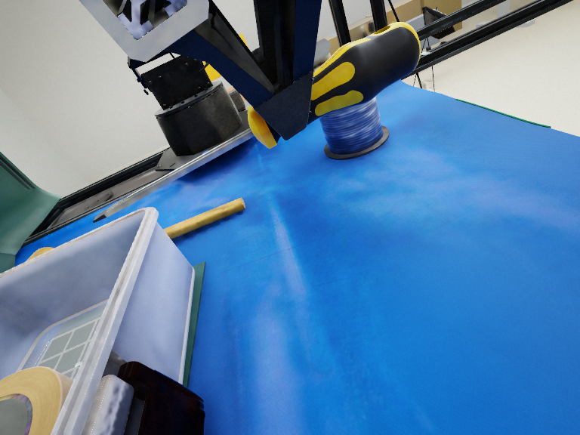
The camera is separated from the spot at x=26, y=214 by 55.3 cm.
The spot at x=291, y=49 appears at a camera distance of 9.9 cm.
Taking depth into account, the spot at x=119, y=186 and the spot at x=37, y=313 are 40.0 cm apart.
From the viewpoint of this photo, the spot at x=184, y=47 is 8.1 cm away.
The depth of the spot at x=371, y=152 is 32.5 cm.
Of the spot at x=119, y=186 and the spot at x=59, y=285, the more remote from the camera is the spot at x=119, y=186.
